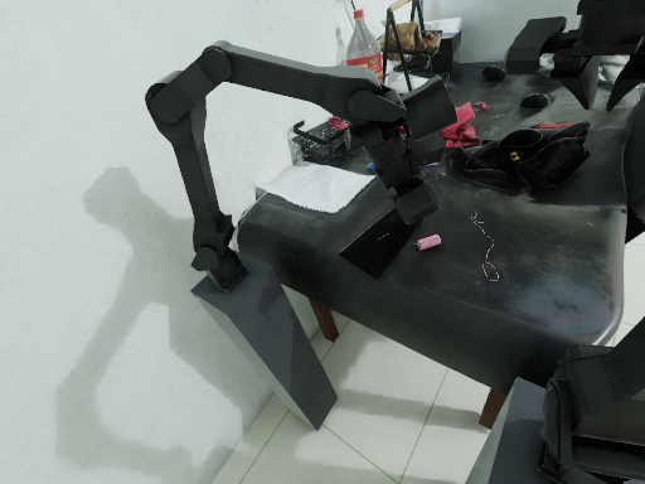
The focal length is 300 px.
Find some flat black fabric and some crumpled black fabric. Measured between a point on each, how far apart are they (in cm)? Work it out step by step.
Flat black fabric: pixel (360, 255), depth ≈ 63.0 cm
Crumpled black fabric: pixel (514, 158), depth ≈ 69.7 cm
Gap across the image ≈ 43.0 cm
Depth gap = 69.7 - 63.0 = 6.7 cm
Straight-line distance = sqrt(gap across the image^2 + depth gap^2) = sqrt(43.0^2 + 6.7^2) = 43.5 cm
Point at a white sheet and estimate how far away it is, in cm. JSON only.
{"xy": [330, 184], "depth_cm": 85.9}
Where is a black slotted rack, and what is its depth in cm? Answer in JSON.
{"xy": [308, 145], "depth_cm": 92.8}
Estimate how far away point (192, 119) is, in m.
0.404
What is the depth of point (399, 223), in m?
0.672
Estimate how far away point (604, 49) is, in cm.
28.3
